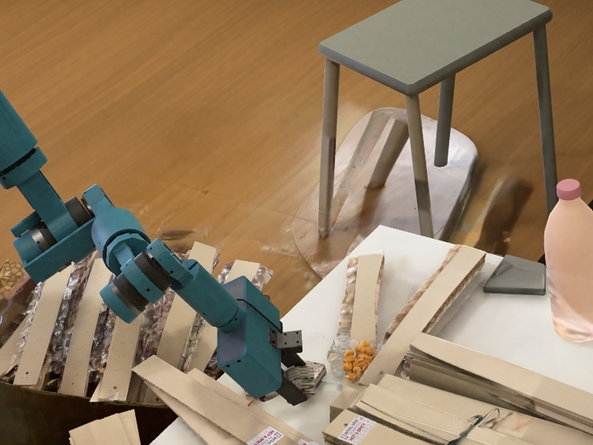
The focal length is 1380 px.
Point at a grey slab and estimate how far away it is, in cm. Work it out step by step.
Position in the image: (530, 273)
Opposite edges: (491, 274), (545, 276)
Apparent size = sqrt((545 - 491)^2 + (276 - 274)^2) = 54 px
Physical size: about 8.2 cm
Distance = focal length * physical size / apparent size = 1380 * 8.2 / 54 = 209.6 cm
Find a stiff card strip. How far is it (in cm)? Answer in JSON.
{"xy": [164, 374], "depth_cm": 203.9}
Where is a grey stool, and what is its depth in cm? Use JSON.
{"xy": [403, 45], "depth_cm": 281.9}
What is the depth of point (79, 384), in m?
2.139
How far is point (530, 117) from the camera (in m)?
3.361
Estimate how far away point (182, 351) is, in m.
2.128
